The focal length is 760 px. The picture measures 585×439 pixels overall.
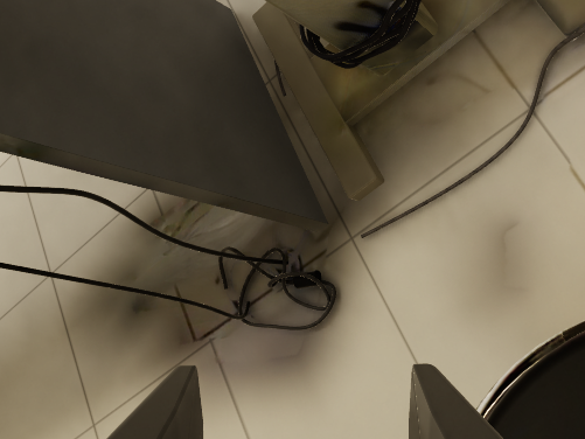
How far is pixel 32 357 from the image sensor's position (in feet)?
5.430

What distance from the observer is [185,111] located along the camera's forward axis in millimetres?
1096

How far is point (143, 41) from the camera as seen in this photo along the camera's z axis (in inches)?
43.82

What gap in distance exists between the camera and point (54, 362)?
1611 mm

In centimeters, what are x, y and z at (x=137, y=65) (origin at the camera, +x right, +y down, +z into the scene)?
(-21.9, -21.7, 105.8)

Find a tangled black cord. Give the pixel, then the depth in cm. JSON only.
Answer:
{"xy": [300, 283], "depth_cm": 126.8}

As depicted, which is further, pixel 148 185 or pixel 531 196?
pixel 531 196

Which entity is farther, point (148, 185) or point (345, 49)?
point (345, 49)

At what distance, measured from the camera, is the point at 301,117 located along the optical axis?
134.4 centimetres

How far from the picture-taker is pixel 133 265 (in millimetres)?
1523

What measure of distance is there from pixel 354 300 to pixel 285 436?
0.826ft

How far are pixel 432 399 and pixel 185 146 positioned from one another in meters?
0.964

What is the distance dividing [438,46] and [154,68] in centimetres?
43.7

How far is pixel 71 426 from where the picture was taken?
60.98 inches

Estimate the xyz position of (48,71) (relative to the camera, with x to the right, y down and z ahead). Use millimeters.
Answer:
(-288, -174, 882)

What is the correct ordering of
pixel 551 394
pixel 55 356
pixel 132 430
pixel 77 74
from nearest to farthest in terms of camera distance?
pixel 132 430
pixel 551 394
pixel 77 74
pixel 55 356

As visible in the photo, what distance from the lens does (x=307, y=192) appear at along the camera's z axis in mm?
1281

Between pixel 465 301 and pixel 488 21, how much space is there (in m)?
0.429
